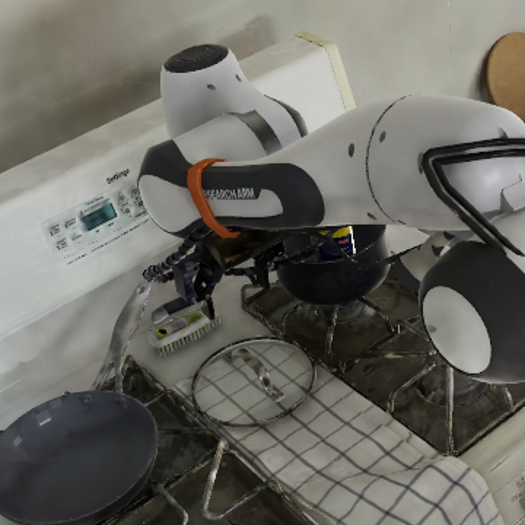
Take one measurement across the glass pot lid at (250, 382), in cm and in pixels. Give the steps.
Real span ≈ 16.6 cm
Endpoints: (192, 382), (315, 382)
Span in the image = 315 - 192 = 123 px
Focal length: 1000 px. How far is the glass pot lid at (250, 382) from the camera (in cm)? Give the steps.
Depth = focal length * real span / span in the image = 1000 * 16.6 / 123 = 135.0 cm
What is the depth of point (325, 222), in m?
0.857
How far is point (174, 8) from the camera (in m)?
1.508
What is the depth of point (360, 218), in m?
0.844
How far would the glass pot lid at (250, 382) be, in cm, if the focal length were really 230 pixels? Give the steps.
Depth = focal length * real span / span in the image = 230 * 16.6 / 123 = 31.0 cm
